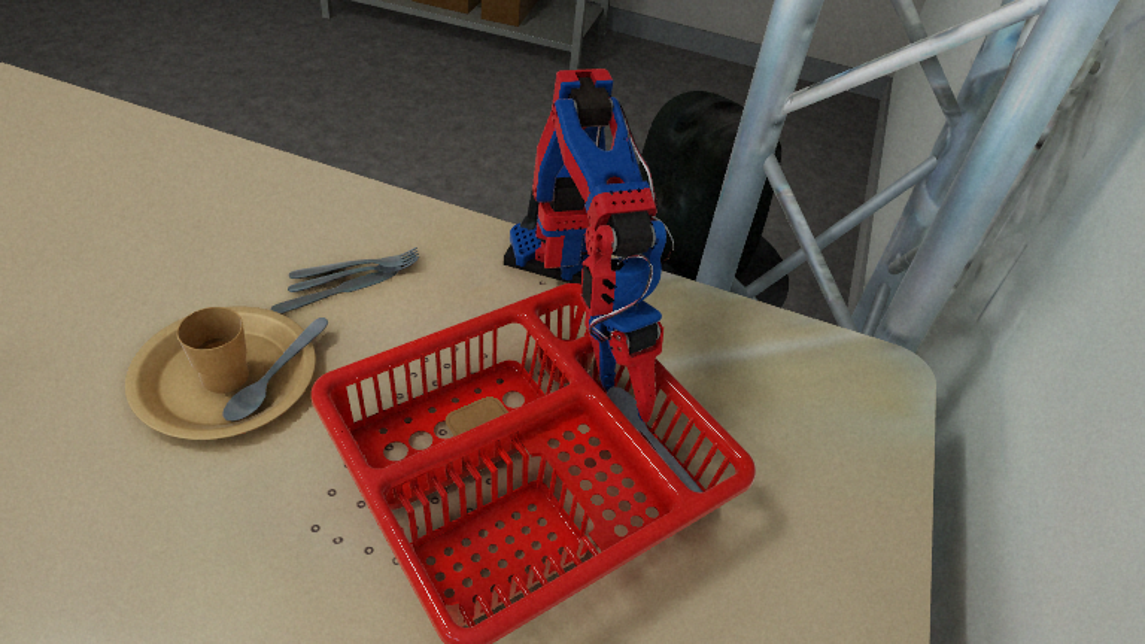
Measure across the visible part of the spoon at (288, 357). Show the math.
Physical size ≈ 13.7 cm
Edges: (227, 420), (327, 319)
Size in pixels = √((327 − 227)² + (420 − 319)²) = 142 px
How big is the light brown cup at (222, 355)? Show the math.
Physical size ≈ 8.0 cm
Edges: (199, 309), (238, 387)
Size in pixels = √((238 − 199)² + (387 − 309)²) = 87 px
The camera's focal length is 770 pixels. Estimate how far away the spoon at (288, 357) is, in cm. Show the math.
Distance from the camera = focal length × physical size ÷ size in pixels = 770 × 13.7 ÷ 142 = 74.3 cm
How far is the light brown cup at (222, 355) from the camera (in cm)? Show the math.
Distance from the camera = focal length × physical size ÷ size in pixels = 770 × 8.0 ÷ 87 = 70.8 cm
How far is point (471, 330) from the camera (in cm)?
71.6
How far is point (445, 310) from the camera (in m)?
0.829
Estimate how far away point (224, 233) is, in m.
0.882
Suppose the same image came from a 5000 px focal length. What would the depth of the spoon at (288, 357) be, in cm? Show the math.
Distance from the camera = focal length × physical size ÷ size in pixels = 5000 × 13.7 ÷ 142 = 482.4 cm
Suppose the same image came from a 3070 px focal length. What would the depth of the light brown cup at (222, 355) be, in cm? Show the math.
Distance from the camera = focal length × physical size ÷ size in pixels = 3070 × 8.0 ÷ 87 = 282.3 cm
